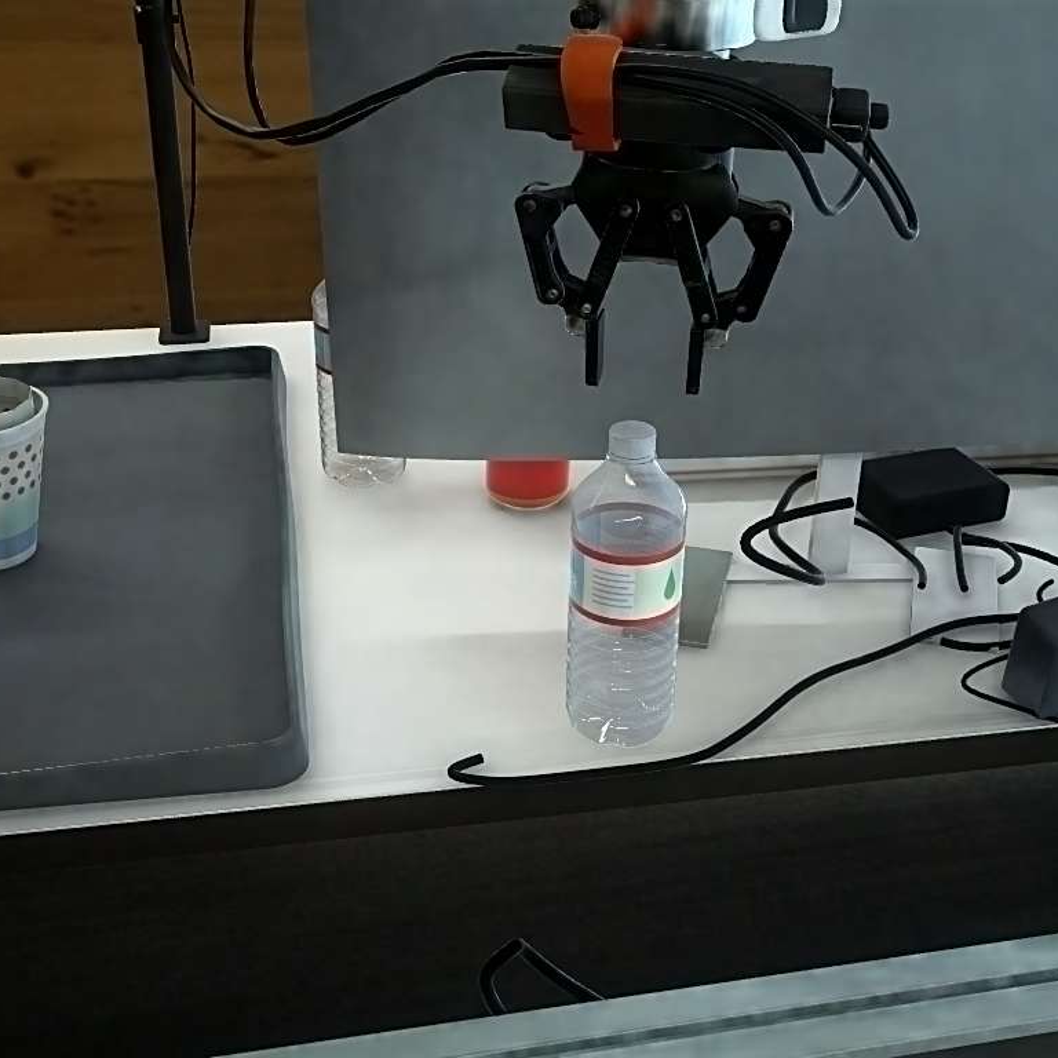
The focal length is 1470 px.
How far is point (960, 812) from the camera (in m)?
1.986
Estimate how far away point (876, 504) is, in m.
1.114
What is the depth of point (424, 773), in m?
0.849
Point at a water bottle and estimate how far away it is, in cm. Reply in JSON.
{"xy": [646, 525], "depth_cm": 79.6}
